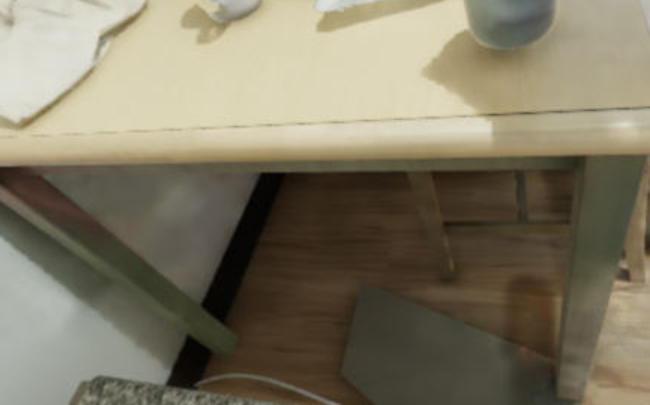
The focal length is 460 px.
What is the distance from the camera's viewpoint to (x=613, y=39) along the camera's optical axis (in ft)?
1.205

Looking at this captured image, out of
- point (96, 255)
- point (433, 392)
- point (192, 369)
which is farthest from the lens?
point (192, 369)

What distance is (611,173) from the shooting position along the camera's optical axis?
14.60 inches

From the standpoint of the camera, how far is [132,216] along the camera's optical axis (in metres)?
1.006

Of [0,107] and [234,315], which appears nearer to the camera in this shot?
[0,107]

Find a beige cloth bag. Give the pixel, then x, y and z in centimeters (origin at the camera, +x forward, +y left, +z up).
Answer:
(8, 9), at (62.0, 40.4, 25.1)

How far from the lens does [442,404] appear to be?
0.962 metres

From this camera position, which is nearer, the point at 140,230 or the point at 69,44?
the point at 69,44

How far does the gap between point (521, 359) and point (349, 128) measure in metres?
0.782

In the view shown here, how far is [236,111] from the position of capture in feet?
1.580

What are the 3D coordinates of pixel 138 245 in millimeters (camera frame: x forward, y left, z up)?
(1024, 385, -85)

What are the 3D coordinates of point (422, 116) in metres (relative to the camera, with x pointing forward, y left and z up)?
(0.388, -0.086, 0.076)

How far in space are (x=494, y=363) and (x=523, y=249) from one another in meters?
0.293

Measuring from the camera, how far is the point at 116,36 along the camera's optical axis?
700 mm

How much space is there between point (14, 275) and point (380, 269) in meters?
0.759

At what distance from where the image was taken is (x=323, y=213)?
1391mm

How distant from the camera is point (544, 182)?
1.192 meters

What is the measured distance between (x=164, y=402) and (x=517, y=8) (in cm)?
63.4
